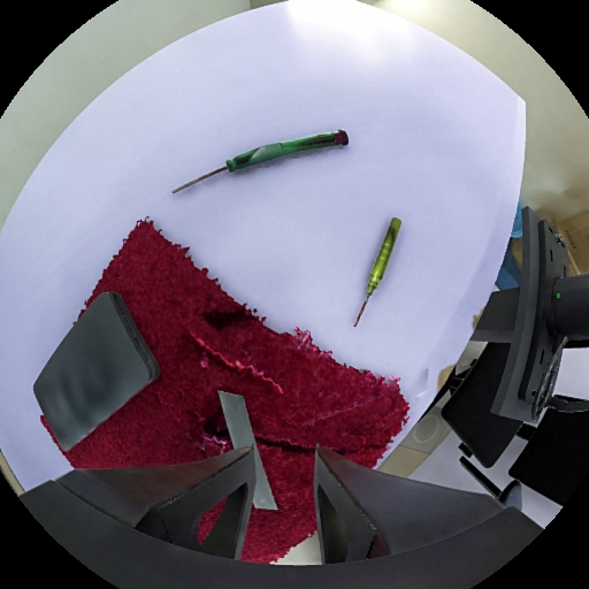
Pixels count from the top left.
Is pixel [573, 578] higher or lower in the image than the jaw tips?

lower

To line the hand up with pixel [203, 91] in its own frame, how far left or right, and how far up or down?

left by 0.094 metres, up by 0.293 metres

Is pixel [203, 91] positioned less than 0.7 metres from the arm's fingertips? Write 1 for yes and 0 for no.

1

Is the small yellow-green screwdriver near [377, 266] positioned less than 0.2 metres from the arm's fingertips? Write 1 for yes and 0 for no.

1

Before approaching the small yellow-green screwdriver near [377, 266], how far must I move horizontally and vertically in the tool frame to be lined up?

right by 0.058 metres, up by 0.093 metres

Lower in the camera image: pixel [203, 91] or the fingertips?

the fingertips

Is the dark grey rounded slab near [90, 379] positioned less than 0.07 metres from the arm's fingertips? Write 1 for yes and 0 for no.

0

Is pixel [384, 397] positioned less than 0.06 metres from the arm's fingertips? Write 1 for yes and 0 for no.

0

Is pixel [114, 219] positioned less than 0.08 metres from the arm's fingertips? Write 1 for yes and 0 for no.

0

